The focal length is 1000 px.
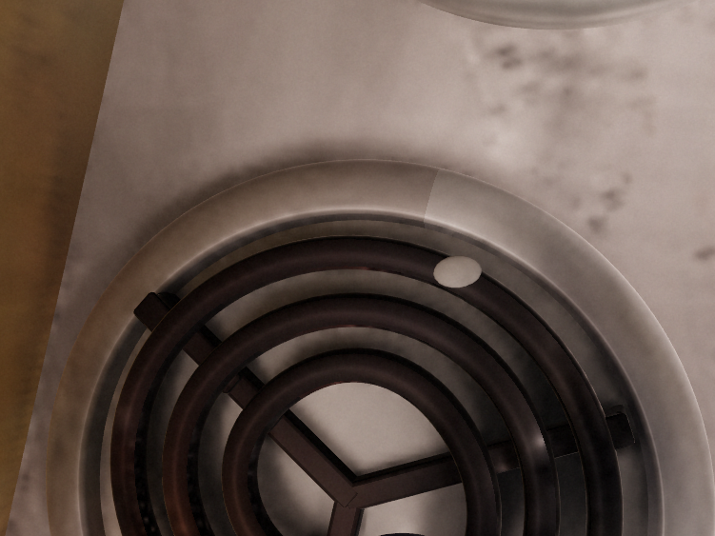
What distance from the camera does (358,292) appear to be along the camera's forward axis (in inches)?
7.60

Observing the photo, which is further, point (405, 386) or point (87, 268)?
point (87, 268)

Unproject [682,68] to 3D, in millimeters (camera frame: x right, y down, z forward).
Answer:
(63, -39, 194)

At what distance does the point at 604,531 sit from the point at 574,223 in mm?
59

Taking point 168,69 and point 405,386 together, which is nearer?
point 405,386

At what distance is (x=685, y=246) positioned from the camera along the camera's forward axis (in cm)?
19.6

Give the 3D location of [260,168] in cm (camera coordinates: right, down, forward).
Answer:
(-2.1, -2.1, 21.2)

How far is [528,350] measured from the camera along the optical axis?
0.184m

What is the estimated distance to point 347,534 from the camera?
0.652 ft

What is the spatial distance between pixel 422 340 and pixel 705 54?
7.8 centimetres

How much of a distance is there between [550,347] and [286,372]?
0.050 meters

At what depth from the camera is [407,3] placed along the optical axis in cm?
20.4

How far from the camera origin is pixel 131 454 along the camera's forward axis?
20.0cm

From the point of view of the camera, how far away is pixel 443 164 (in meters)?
0.204

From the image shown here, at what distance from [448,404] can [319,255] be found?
0.037m

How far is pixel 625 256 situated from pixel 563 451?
0.132 ft

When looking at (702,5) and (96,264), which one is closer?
(702,5)

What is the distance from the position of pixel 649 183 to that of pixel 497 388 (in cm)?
5.1

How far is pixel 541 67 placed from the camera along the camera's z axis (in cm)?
20.0

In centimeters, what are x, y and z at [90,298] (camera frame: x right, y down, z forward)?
(-5.8, 0.7, 22.0)

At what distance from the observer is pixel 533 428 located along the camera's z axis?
184 millimetres
